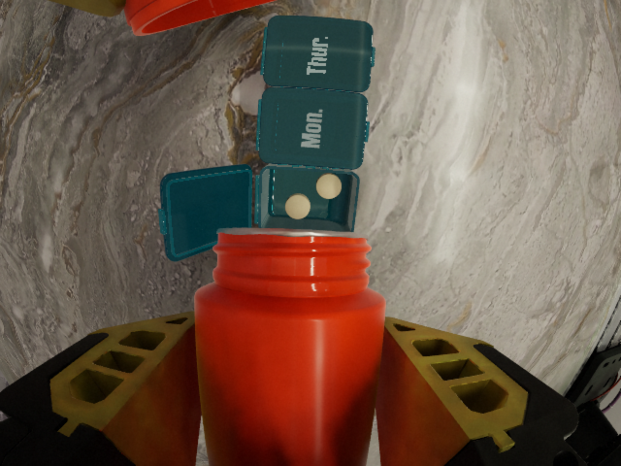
From where the picture was taken, point (387, 26) is about 107 mm away.
In camera coordinates, the cream pill located at (296, 212) has a depth of 127 mm.
The camera is separated from the orange pill bottle located at (298, 309) by 56 mm.
Seen from the camera, point (205, 452) lies further off than point (77, 165) by about 90 mm.
The camera sees point (467, 290) at a depth of 151 mm.
